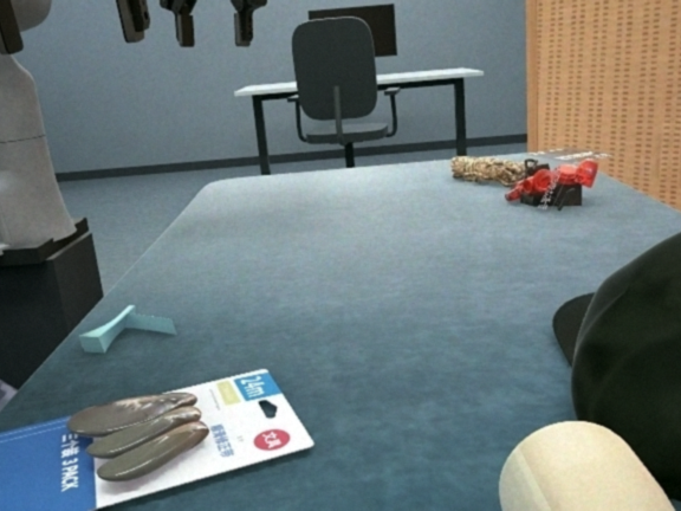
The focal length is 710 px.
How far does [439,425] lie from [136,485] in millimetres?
187

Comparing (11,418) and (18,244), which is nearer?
(11,418)

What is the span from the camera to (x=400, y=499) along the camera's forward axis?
15.18 inches

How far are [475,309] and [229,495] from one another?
315 millimetres

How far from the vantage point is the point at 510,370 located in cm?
52.1

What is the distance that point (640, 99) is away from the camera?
160.1 centimetres

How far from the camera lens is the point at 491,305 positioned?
649mm

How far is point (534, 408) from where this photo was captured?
46.5 cm

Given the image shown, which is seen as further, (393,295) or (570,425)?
(393,295)

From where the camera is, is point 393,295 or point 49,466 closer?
point 49,466

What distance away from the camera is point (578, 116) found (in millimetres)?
1738

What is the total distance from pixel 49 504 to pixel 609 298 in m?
0.354

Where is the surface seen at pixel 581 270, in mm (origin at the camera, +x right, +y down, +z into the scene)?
(245, 15, 722)

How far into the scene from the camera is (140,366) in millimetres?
589

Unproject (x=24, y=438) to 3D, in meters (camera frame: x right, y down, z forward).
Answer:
(-0.210, 0.121, 0.478)

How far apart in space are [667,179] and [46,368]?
142.8 centimetres

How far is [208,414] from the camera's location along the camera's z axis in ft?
1.597

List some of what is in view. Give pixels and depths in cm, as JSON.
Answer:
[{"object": "pale bent strip", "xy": [151, 319], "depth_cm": 65.9}]
